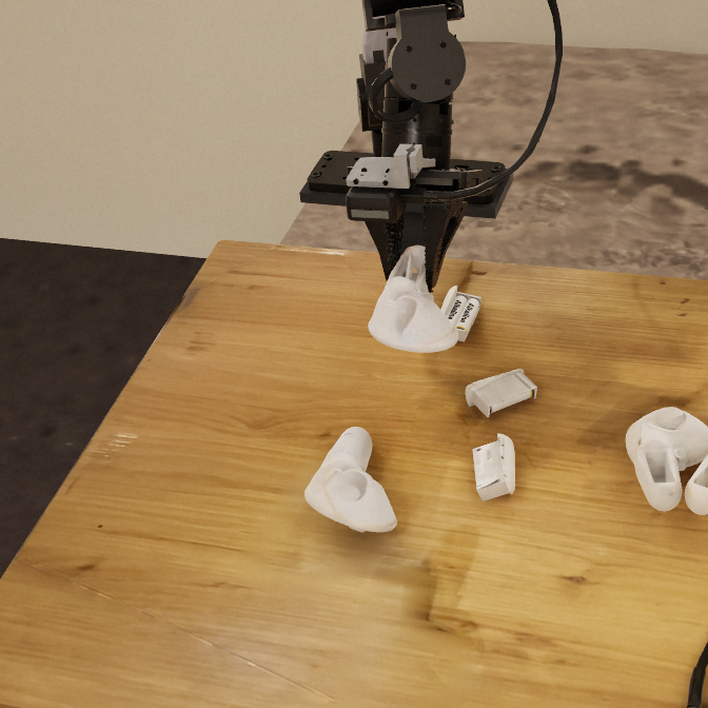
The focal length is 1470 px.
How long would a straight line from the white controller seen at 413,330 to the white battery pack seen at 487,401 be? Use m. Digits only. 0.10
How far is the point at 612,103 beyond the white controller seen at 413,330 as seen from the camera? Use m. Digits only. 0.91
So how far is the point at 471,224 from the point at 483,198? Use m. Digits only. 0.37
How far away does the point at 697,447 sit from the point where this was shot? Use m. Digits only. 1.13
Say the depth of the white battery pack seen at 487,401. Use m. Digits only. 1.21
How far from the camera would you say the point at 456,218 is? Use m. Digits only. 1.23
